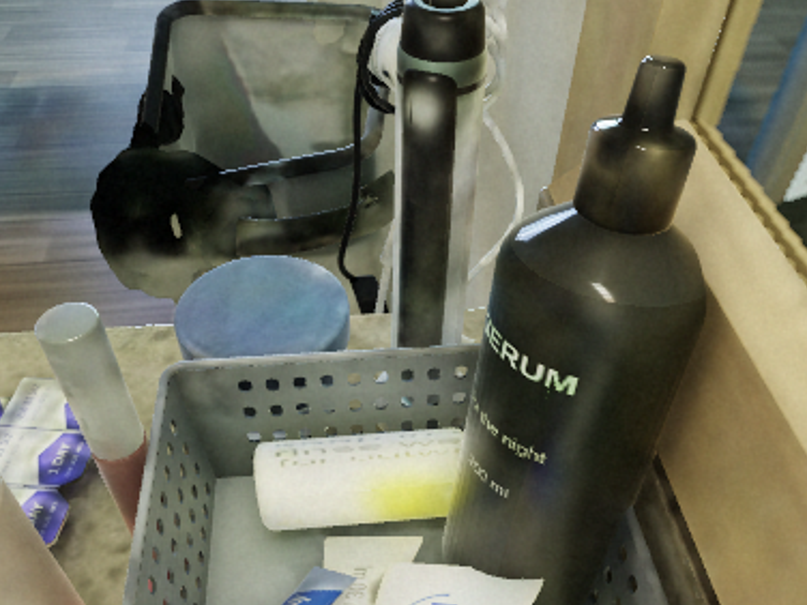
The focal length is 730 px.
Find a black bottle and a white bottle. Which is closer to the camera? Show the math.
Black bottle: pixel (580, 325), depth: about 17.4 cm
White bottle: pixel (376, 464), depth: about 26.6 cm
Compare the depths: 17.4 < 26.6
Answer: black bottle
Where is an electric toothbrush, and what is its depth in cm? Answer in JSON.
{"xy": [441, 127], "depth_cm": 20.8}
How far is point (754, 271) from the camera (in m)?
0.171
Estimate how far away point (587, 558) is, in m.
0.227
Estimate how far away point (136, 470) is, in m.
0.234
